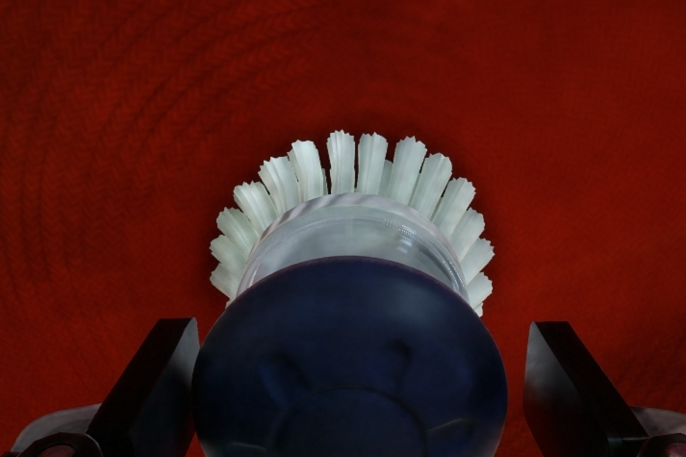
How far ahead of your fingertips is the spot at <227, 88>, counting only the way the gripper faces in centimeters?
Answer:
4.8
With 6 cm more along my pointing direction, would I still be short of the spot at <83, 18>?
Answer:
no
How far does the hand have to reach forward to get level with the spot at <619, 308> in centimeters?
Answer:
4.8
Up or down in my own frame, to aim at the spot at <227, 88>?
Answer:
up
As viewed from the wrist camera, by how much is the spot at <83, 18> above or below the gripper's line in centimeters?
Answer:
up by 6.0
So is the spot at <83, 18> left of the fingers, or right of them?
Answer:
left
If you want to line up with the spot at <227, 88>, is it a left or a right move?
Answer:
left
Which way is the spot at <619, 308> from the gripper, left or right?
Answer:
right
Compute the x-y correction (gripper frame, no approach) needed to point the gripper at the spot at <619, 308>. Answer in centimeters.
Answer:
right by 7.1, then down by 1.8
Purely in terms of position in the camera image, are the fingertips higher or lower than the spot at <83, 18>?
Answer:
lower
